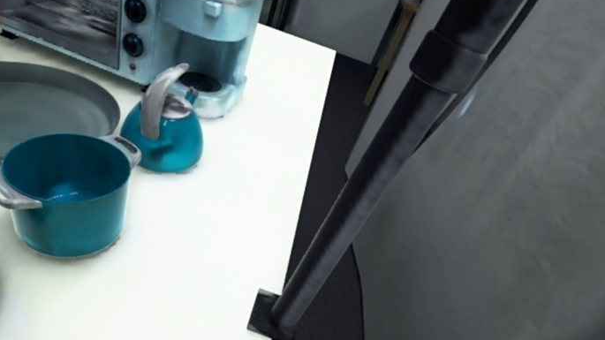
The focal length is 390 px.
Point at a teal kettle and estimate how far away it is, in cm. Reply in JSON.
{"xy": [185, 141], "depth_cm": 52.8}
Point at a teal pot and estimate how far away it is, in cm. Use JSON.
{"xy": [60, 214], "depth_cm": 34.7}
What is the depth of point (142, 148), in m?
0.517
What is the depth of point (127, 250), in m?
0.422
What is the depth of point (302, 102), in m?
0.873
